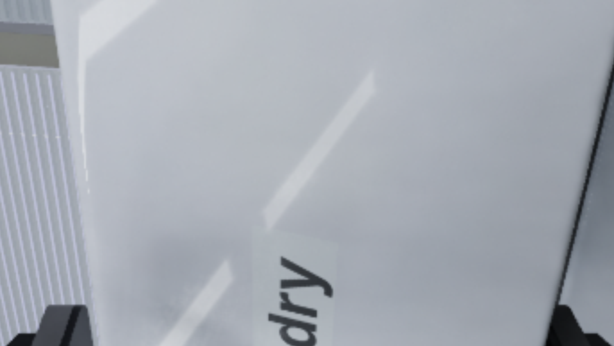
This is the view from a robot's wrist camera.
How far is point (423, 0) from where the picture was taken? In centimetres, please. 10.8
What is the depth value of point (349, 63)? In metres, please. 0.116
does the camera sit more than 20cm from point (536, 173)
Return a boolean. False
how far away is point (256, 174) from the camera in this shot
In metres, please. 0.131
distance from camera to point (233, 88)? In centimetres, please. 12.4
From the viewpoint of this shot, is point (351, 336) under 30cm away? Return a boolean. True
